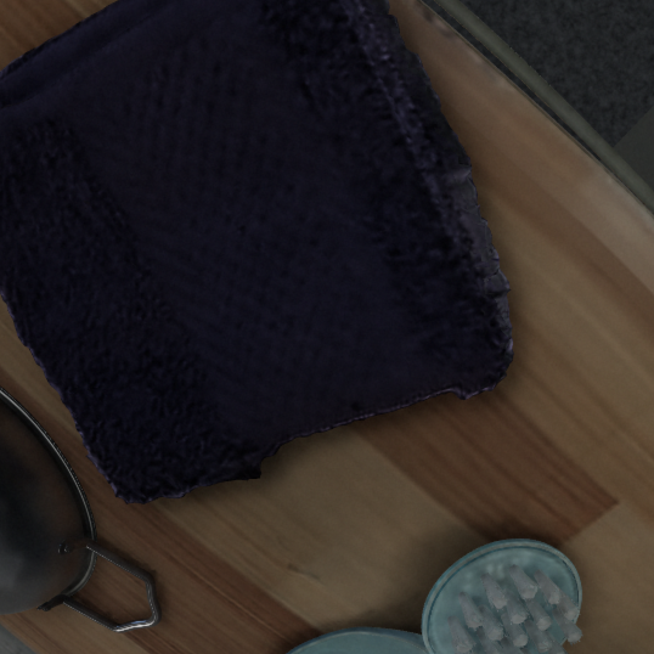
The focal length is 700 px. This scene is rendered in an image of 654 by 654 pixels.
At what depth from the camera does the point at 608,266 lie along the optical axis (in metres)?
0.134

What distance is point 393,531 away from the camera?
172mm

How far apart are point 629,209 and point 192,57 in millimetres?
90

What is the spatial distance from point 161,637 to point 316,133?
17.0cm

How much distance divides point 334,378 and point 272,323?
1.7cm

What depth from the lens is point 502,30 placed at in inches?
25.58

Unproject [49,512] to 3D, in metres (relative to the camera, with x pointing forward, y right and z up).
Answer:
(0.181, -0.077, -0.053)

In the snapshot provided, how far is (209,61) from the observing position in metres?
0.124

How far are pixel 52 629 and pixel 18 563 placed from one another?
0.064 meters

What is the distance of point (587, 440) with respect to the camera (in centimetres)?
15.1

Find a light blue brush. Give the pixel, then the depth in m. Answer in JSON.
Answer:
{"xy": [513, 631], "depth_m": 0.151}

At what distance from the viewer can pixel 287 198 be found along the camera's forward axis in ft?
0.435

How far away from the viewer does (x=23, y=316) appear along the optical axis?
0.157 meters

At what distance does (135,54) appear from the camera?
0.411ft

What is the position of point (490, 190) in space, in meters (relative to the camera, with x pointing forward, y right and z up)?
(0.133, 0.032, 0.026)

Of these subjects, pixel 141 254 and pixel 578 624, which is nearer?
pixel 141 254

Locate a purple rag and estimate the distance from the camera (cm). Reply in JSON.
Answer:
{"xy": [328, 244], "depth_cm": 13.5}
